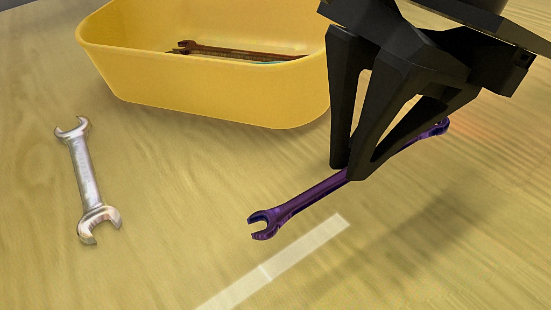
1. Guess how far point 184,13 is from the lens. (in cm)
About 47.4 centimeters
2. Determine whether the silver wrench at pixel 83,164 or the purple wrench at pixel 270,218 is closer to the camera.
The purple wrench
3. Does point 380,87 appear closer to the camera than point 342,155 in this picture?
Yes
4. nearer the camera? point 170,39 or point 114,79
Point 114,79
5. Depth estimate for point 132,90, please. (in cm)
About 37.3 centimeters
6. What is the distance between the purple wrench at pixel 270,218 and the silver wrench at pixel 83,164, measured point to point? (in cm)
About 19.2 centimeters
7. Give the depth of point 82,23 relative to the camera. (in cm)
About 38.1 centimeters
